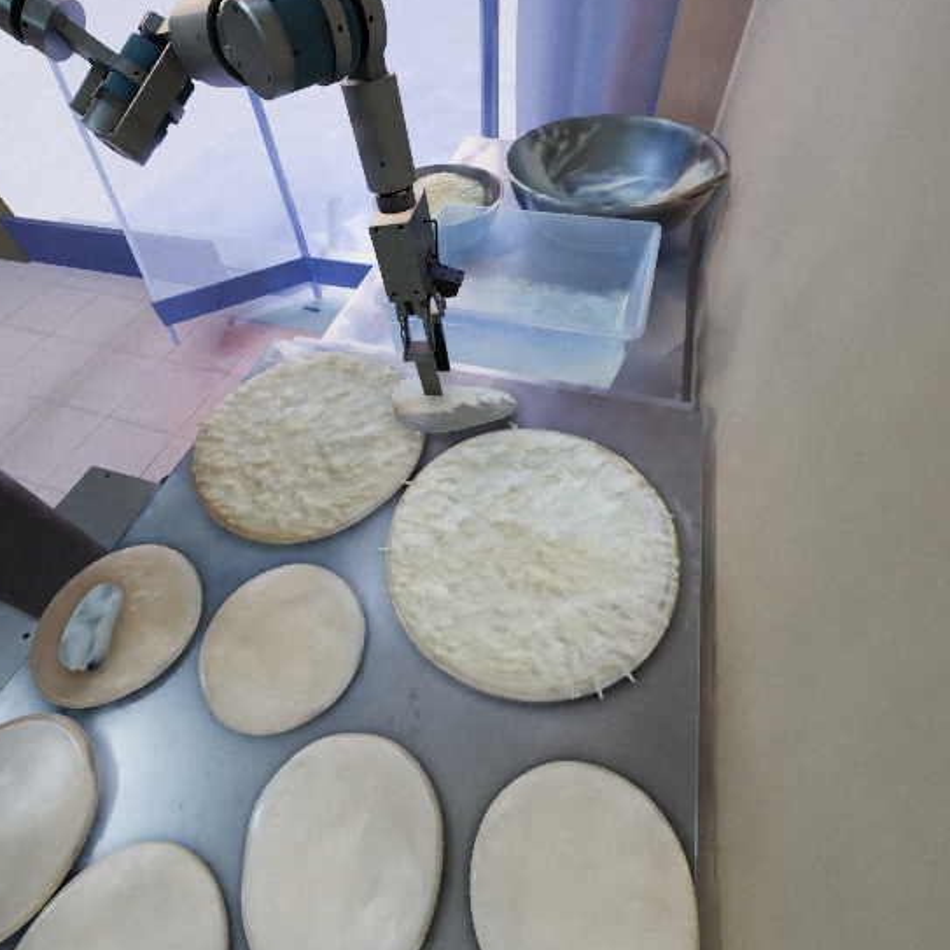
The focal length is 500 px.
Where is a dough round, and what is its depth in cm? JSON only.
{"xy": [550, 912], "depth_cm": 33.6}
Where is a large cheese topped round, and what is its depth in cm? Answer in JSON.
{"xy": [249, 459], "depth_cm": 59.2}
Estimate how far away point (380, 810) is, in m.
0.380
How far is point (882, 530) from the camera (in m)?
0.254
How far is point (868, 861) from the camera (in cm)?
21.5
